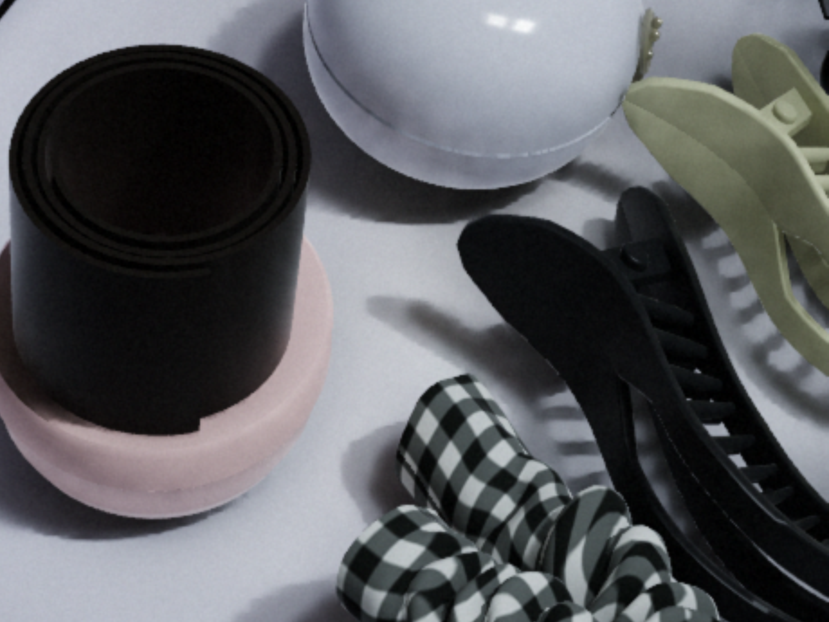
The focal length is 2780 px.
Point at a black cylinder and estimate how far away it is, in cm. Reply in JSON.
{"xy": [195, 298], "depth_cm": 35.8}
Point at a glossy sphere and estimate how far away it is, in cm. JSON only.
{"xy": [492, 36], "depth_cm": 41.0}
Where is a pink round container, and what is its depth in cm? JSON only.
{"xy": [62, 453], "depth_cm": 38.9}
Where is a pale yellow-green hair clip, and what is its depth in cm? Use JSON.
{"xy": [757, 141], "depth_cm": 41.6}
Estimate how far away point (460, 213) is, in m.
0.44
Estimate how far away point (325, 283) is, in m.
0.40
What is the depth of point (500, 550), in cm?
38.1
